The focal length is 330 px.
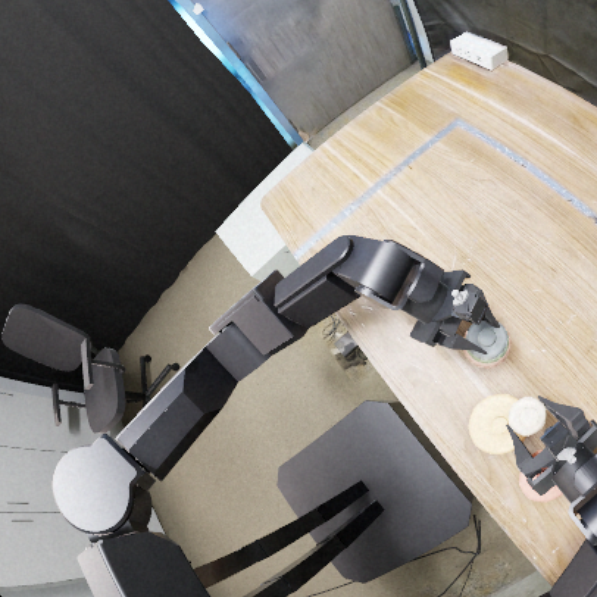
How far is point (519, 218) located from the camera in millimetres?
455

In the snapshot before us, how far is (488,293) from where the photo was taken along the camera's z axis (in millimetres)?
457

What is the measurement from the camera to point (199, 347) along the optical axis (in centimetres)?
200.4

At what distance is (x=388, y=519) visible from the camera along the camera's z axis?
0.961 metres

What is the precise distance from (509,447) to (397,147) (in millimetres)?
612

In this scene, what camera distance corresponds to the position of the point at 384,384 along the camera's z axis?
135.3 cm

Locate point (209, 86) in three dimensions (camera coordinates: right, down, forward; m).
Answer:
(-0.516, -1.086, 1.429)

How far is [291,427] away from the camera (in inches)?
60.14

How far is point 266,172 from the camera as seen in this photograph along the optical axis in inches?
80.23

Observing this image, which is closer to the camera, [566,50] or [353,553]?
[566,50]

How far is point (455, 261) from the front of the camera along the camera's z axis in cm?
50.1

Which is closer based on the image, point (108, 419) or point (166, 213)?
point (108, 419)

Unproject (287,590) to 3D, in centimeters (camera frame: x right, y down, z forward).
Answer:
(-5.7, 58.6, 48.0)

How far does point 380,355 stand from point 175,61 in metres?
1.623

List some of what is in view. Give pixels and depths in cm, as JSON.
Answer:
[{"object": "white power socket box", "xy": [472, 43], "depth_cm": 55.2}]

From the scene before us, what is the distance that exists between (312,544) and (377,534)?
52.5 cm

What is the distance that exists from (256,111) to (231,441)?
185.8 cm

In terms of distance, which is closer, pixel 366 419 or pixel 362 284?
pixel 362 284
